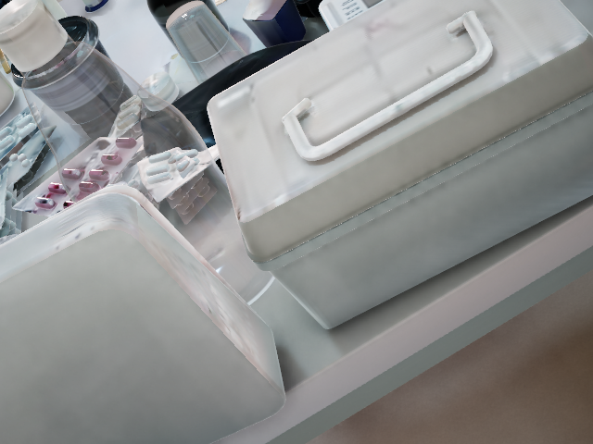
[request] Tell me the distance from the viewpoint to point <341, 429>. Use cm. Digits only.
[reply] 143.8
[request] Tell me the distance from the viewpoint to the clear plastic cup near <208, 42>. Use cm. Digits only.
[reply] 77.3
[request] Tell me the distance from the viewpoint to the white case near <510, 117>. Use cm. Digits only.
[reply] 49.0
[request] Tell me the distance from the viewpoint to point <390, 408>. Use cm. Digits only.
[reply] 142.3
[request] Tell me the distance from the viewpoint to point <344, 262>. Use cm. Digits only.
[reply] 53.3
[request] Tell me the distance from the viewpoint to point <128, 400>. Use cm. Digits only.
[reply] 50.8
